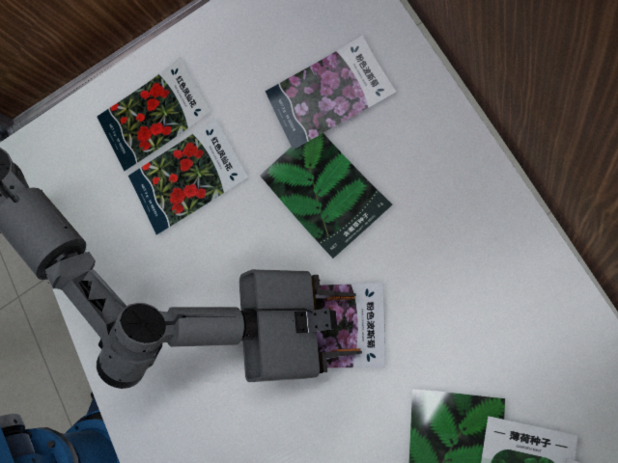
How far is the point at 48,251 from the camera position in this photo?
2.676 ft

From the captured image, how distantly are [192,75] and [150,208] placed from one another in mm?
228

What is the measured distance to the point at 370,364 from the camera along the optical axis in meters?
0.947

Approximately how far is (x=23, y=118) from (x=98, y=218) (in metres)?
0.266

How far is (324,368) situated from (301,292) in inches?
3.99

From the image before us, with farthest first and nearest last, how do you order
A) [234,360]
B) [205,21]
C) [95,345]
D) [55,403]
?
[55,403] → [205,21] → [95,345] → [234,360]

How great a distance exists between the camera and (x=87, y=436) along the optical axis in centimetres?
104.6

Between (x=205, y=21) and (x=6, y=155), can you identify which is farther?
(x=205, y=21)

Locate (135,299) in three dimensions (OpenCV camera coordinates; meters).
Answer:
(-0.267, 0.105, 1.066)

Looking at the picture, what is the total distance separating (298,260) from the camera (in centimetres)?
100.9

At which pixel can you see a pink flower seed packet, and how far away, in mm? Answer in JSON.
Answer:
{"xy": [338, 90], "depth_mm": 1041}

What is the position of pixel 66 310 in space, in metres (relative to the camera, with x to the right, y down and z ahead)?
(-0.385, 0.125, 1.095)

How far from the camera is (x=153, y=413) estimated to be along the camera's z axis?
40.17 inches

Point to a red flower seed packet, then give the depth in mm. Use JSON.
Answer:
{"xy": [207, 160], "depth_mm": 1078}

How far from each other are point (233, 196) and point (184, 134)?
0.451ft

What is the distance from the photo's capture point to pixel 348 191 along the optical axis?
100.6 centimetres

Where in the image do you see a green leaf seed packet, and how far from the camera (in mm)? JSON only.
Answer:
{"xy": [332, 191], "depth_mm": 1012}

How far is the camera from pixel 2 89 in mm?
1188

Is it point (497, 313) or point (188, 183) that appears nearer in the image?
point (497, 313)

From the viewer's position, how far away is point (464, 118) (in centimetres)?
98.7
